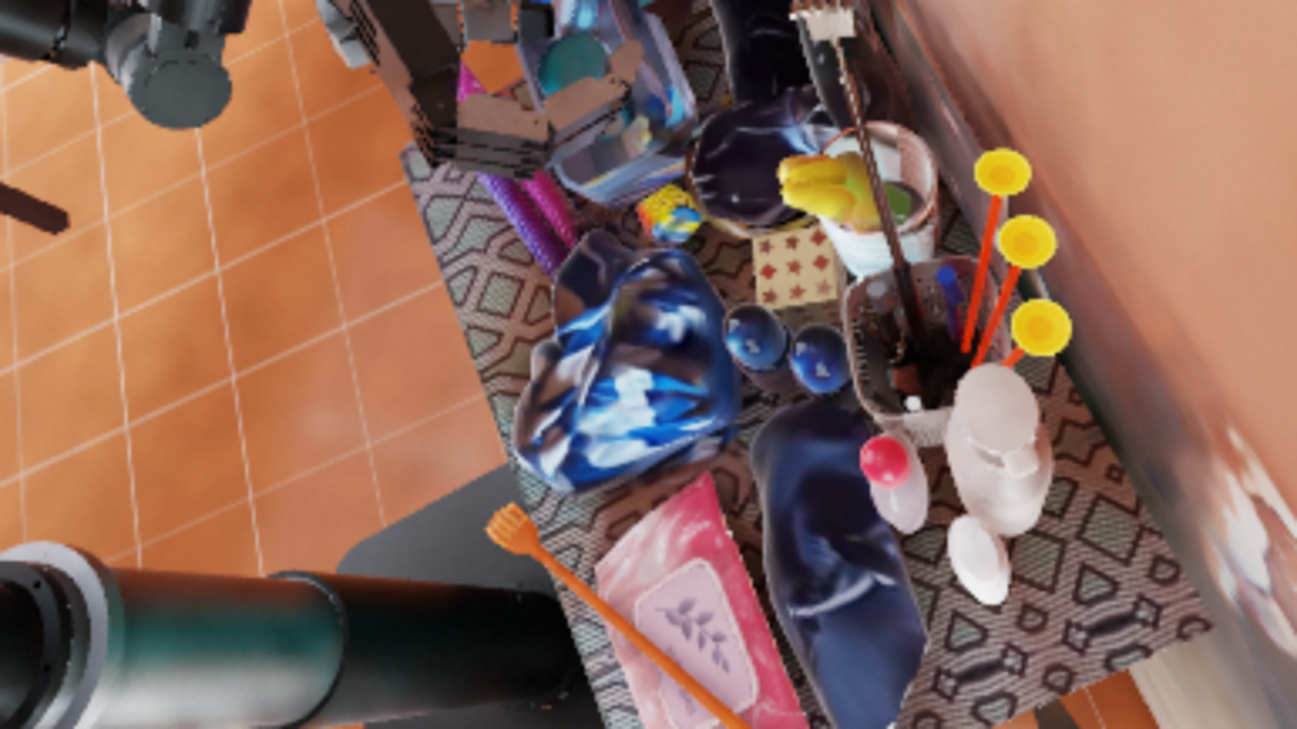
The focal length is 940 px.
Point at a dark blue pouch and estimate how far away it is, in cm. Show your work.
Pixel: (845, 623)
Edge pixels: (776, 610), (910, 574)
Span in pixels = sqrt((910 - 776)^2 + (610 - 574)^2) = 139 px
Actual span ≈ 9.0 cm
Depth = focal length * actual span / span in pixels = 940 * 9.0 / 139 = 60.9 cm
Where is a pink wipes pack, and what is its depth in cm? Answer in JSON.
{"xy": [666, 589], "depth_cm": 61.8}
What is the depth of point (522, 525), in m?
0.652
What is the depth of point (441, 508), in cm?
153.4
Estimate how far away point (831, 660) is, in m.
0.561
